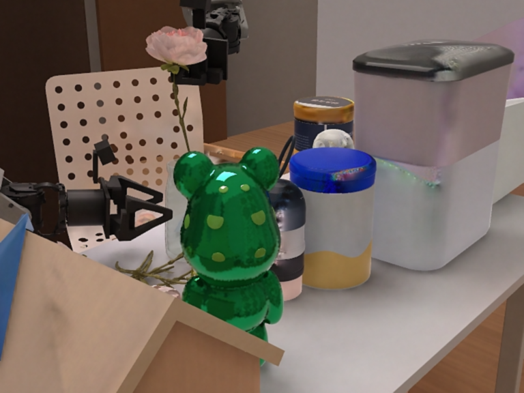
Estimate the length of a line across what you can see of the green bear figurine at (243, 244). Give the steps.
Real span ≈ 10.8 cm
Opposite edges: (180, 246), (280, 244)
Span in the image = √((280 − 180)² + (246 − 244)²) = 100 px
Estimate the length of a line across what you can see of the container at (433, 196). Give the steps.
Real span ≈ 29.6 cm
Opposite edges: (433, 81), (433, 270)
Span in the image = 270 − 81 = 189 px
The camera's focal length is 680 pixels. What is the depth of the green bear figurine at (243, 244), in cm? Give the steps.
Depth = focal length × real span / span in the image = 680 × 10.8 / 100 = 73.4 cm
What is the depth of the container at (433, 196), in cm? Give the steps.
Depth = focal length × real span / span in the image = 680 × 29.6 / 189 = 106.5 cm
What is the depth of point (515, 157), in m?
1.386
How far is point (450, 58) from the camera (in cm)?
97.5
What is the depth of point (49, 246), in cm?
54.9
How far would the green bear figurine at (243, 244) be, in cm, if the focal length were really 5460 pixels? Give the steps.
Depth = focal length × real span / span in the image = 5460 × 10.8 / 100 = 589.7 cm
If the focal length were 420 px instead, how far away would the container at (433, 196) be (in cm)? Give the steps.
Depth = focal length × real span / span in the image = 420 × 29.6 / 189 = 65.8 cm
